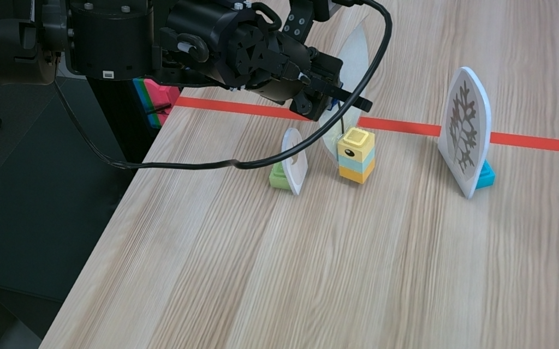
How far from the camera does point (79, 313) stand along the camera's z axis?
62.8cm

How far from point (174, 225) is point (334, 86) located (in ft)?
0.991

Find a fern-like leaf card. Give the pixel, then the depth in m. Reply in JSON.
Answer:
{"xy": [474, 137], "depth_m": 0.602}

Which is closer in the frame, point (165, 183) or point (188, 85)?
point (188, 85)

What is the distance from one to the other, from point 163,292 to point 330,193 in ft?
0.756

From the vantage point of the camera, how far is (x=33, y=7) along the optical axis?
1.205 ft

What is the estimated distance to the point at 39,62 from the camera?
1.251 feet

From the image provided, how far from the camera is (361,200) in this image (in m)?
0.679

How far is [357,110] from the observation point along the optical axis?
0.658 m

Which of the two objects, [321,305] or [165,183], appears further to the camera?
[165,183]

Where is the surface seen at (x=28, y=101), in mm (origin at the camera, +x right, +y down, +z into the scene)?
(-928, -270, 2069)

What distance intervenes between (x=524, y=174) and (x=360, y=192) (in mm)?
197

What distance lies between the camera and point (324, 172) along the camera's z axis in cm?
71.4

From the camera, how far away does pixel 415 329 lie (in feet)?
1.864

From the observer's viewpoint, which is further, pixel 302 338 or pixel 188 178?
pixel 188 178

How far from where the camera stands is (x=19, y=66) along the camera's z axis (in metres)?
0.379

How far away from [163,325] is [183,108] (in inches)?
13.48

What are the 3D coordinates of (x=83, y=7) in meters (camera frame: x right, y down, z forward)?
(-0.134, -0.114, 0.384)
